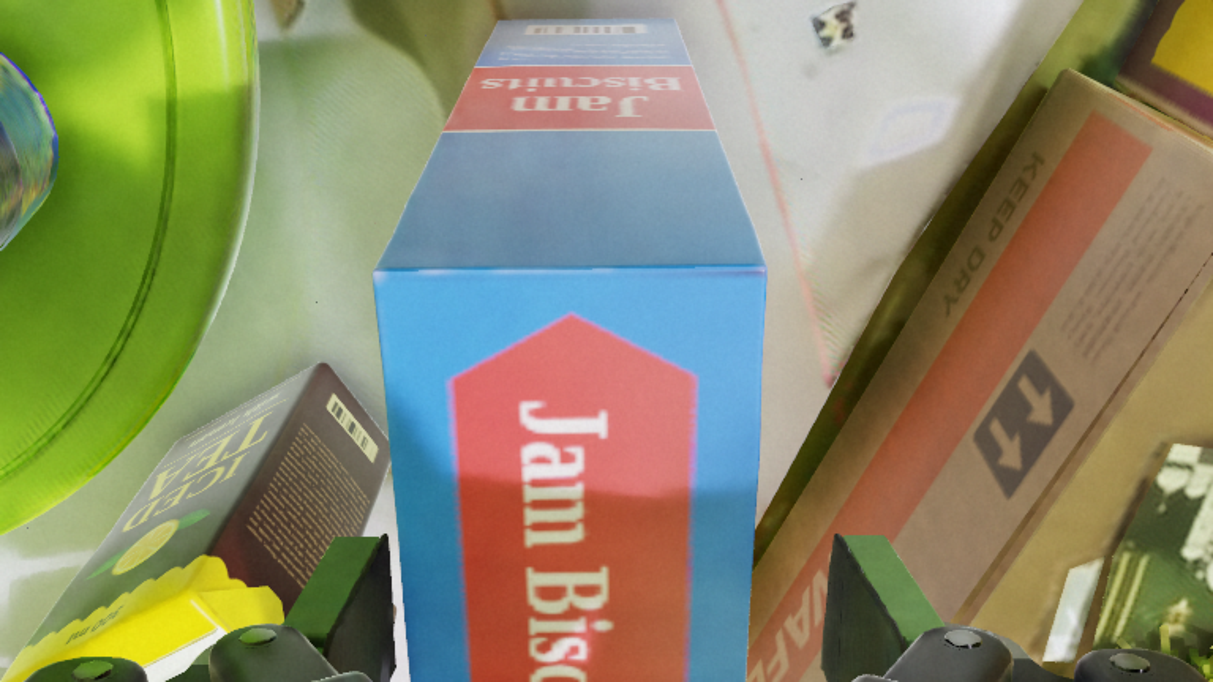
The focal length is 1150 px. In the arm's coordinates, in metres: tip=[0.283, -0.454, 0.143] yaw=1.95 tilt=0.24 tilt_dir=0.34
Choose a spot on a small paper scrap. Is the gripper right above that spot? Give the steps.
Small paper scrap: pixel (841, 27)
Spot straight below the gripper: (613, 242)
Gap right in the picture ≈ 0.064 m
Gap up in the picture ≈ 0.066 m
Picture right, in the arm's axes = (cos(yaw), sin(yaw)) = (cos(1.95), sin(1.95)) = (-0.370, 0.929)
Picture up, in the arm's axes = (-sin(yaw), cos(yaw)) = (-0.929, -0.370)
Move = gap right × picture right + gap up × picture up = 0.064 × (-0.370, 0.929) + 0.066 × (-0.929, -0.370) = (-0.085, 0.035) m
Goal = tip + move = (0.283, -0.454) + (-0.085, 0.035) = (0.198, -0.419) m
Length of the move = √((-0.085)² + 0.035²) = 0.092 m
Lined up (within 0.02 m)? 0.092 ≥ 0.02, so no
